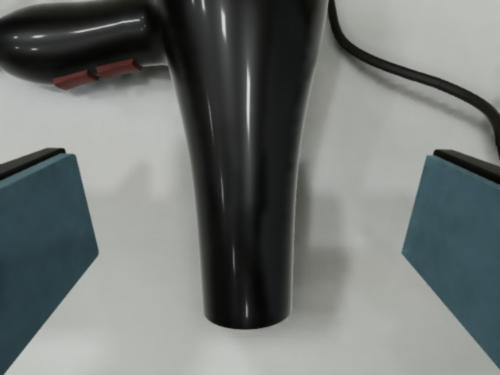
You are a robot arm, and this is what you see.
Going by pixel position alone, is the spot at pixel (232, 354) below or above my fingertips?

Below.

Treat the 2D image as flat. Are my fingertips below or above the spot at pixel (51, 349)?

Above.

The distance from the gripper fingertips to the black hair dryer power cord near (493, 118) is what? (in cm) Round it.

17 centimetres.

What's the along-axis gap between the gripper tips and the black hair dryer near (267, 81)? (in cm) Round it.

5 centimetres.

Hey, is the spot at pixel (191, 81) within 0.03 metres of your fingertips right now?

No.

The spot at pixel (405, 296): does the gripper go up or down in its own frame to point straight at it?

Down.

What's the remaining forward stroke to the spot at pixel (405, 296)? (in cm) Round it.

6 centimetres.

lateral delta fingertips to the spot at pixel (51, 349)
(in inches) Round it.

Left 4 inches.

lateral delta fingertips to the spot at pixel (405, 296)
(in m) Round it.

Right 0.09 metres.

